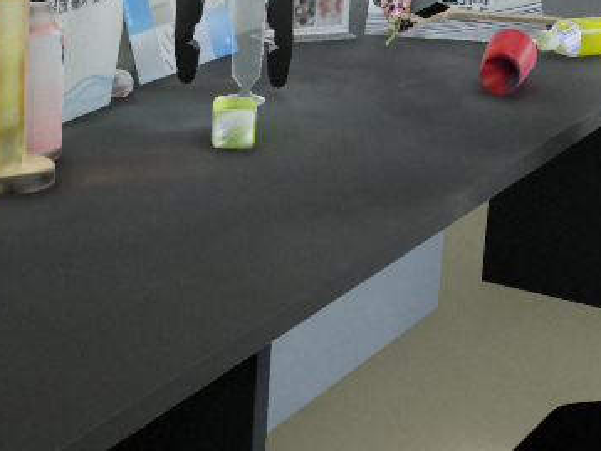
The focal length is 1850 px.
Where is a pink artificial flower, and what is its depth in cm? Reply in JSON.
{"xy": [390, 9], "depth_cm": 276.6}
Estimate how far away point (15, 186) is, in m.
2.043
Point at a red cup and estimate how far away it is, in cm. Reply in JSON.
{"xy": [504, 59], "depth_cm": 258.5}
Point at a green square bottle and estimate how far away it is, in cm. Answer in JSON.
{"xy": [224, 116], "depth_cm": 224.9}
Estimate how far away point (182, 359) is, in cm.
163.9
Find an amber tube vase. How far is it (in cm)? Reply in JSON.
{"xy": [9, 101], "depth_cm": 202.3}
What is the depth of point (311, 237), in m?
1.975
